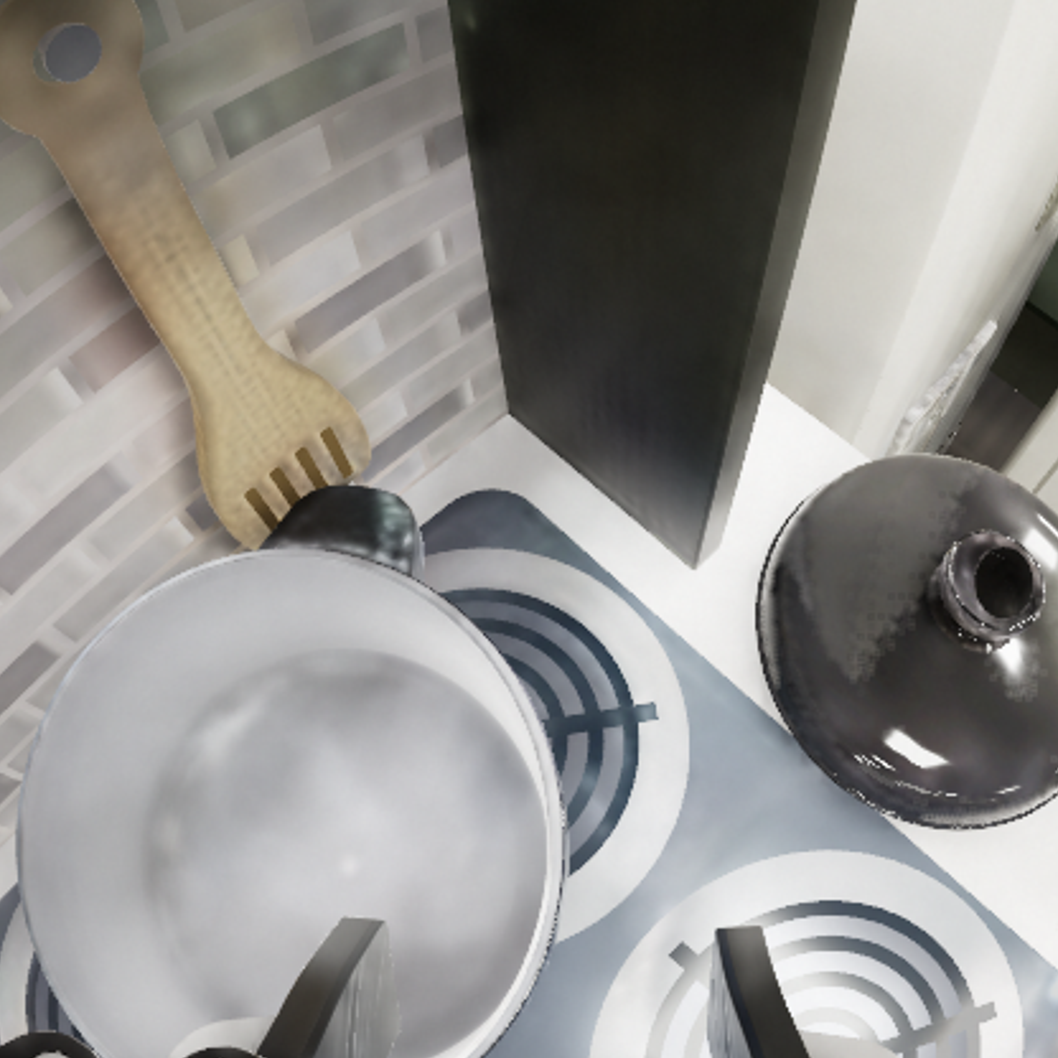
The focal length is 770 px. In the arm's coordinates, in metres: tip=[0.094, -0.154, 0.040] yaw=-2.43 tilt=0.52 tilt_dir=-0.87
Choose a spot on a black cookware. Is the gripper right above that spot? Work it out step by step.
Black cookware: at (1003, 690)
Where the gripper would land: (574, 957)
Error right in the image ≈ 0.114 m
Error up in the image ≈ 0.062 m
Image right, in the arm's axes = (cos(yaw), sin(yaw)) = (cos(-2.43), sin(-2.43)) = (-0.757, -0.653)
Image up, in the arm's axes = (-sin(yaw), cos(yaw)) = (0.653, -0.757)
Move = error right × image right + error up × image up = 0.114 × (-0.757, -0.653) + 0.062 × (0.653, -0.757) = (-0.046, -0.121) m
New position = tip + move = (0.094, -0.154) + (-0.046, -0.121) = (0.048, -0.275) m
Length of the move = √((-0.046)² + (-0.121)²) = 0.129 m
Lined up (within 0.02 m)? 0.129 ≥ 0.02, so no
